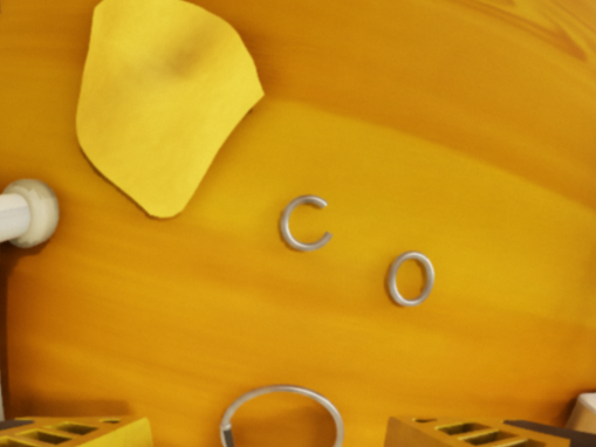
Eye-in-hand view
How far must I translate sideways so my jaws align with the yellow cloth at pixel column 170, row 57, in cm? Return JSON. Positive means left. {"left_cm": 3.6}
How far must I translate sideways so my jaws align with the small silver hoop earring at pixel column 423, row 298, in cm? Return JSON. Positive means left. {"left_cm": -5.6}
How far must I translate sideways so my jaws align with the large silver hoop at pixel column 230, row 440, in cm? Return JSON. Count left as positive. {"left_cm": 1.7}
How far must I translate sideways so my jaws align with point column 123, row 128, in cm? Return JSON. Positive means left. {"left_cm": 5.0}
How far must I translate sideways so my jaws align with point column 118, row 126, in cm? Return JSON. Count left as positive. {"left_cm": 5.2}
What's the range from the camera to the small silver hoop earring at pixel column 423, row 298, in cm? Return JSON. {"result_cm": 13.1}
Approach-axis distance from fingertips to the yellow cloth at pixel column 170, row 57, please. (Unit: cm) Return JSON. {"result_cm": 3.3}
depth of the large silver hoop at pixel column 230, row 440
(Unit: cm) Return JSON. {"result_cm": 14.0}
